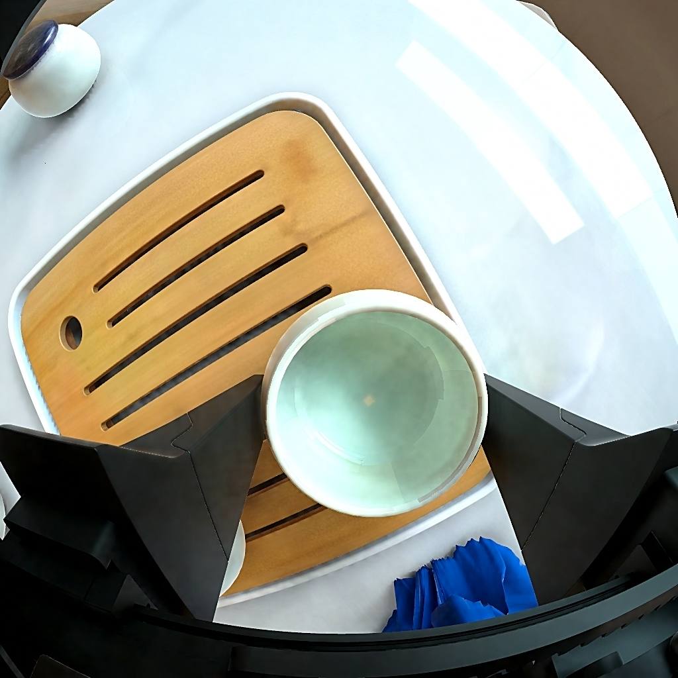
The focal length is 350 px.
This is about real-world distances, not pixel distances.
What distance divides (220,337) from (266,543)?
9.4 cm

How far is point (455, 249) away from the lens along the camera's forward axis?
15.7 cm

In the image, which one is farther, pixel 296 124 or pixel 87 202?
pixel 87 202

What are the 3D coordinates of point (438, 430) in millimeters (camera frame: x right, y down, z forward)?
(34, 31, 115)

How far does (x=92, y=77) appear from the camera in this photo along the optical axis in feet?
0.471

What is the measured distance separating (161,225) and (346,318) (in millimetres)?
93

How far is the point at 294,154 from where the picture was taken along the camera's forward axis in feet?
0.437

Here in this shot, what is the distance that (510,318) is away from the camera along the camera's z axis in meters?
0.158

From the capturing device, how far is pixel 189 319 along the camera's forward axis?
0.156 meters

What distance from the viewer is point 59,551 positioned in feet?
0.116

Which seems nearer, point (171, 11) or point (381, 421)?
point (381, 421)

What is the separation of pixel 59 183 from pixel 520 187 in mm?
272

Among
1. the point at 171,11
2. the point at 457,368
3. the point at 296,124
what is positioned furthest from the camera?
the point at 171,11

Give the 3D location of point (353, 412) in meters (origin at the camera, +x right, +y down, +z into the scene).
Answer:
(0.005, 0.026, 0.122)

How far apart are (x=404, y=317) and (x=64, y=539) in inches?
4.17

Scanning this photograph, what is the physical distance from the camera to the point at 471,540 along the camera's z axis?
15.5 centimetres

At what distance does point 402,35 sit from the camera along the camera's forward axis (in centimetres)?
15.3

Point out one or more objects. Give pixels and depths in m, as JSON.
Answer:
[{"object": "tea cup", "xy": [377, 444], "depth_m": 0.120}, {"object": "wooden slatted tray", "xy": [289, 162], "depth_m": 0.133}, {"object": "white tea canister", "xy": [77, 64], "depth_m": 0.125}]
